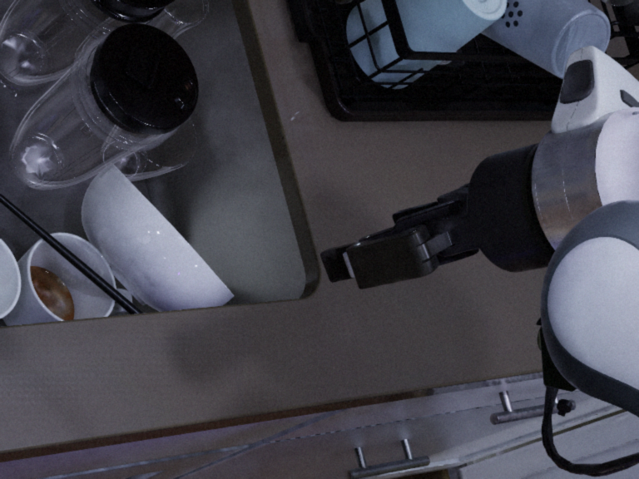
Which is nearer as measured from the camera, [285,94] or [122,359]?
[122,359]

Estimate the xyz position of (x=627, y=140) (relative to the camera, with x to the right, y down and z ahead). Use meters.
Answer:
(0.172, -0.055, 1.007)

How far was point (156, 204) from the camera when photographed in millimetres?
1729

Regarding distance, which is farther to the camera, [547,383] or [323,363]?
[323,363]

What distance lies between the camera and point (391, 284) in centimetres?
163.8

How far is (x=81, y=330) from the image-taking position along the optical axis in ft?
4.584

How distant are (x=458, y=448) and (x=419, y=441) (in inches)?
16.76

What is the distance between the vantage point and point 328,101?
1657 millimetres

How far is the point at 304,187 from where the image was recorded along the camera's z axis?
1.608 meters

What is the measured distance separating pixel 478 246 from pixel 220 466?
2.678ft

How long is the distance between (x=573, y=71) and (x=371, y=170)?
1.984 ft

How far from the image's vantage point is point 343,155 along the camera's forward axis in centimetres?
165.5

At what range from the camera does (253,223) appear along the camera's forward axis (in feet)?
5.413

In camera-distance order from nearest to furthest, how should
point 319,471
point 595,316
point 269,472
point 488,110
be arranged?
point 595,316, point 488,110, point 269,472, point 319,471

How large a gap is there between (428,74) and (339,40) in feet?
0.377

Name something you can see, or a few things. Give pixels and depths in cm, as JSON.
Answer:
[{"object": "black dish rack", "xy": [406, 52], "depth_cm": 158.4}, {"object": "clear blender cup", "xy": [86, 138], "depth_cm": 153.2}, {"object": "white bowl", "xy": [146, 243], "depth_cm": 155.0}]

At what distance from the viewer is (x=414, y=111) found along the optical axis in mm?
1731

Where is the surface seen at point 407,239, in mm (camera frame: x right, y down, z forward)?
(52, 0, 1074)
